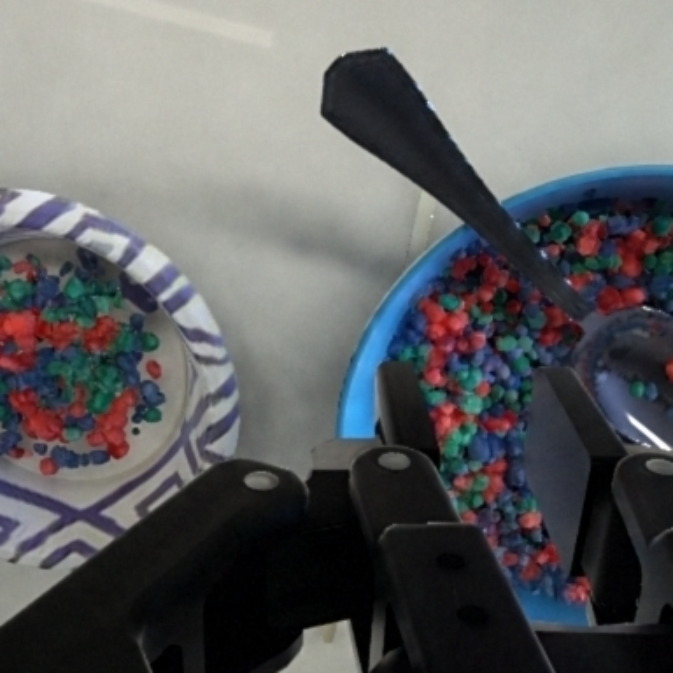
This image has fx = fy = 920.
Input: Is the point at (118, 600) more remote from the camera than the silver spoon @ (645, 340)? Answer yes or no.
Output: no
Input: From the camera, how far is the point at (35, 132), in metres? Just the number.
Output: 0.328
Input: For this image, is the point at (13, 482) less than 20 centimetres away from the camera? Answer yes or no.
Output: no
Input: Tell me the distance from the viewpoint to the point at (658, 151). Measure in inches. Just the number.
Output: 12.6
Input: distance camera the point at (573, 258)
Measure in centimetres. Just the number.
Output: 30.0
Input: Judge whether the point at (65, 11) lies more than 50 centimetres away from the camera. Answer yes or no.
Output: no
